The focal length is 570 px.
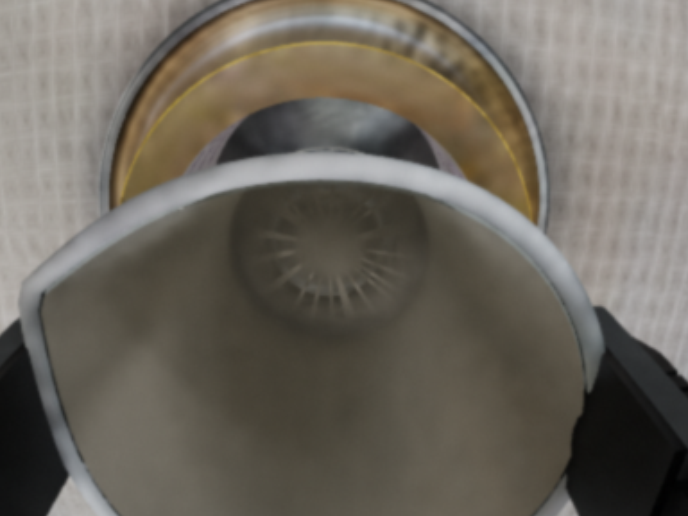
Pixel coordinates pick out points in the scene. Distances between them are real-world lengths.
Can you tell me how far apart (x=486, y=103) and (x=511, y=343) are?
9.4 cm

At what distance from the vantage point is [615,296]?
0.19m

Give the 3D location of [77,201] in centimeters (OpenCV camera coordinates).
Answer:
(-9.0, -1.9, 17.6)

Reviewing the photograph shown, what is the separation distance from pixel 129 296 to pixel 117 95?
0.10 m

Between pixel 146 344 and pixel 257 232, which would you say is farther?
pixel 257 232

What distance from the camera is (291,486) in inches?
4.04

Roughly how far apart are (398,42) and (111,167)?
3.66 inches

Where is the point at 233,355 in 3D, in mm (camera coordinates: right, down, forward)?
(-25, 22, 126)

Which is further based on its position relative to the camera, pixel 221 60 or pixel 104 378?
pixel 221 60

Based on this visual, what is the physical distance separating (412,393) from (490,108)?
0.09m

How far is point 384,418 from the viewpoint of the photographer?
117 mm

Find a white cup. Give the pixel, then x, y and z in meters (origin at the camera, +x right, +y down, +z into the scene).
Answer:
(378,434), at (0.007, 0.037, 0.113)

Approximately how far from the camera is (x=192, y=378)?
0.11 meters

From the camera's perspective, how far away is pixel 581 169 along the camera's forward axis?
0.575 feet

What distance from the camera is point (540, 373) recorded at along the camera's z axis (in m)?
0.08

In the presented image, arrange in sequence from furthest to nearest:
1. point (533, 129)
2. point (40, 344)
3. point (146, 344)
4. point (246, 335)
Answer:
point (533, 129), point (246, 335), point (146, 344), point (40, 344)

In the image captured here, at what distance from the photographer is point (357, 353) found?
5.58 inches

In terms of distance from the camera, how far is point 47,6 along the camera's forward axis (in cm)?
15.4
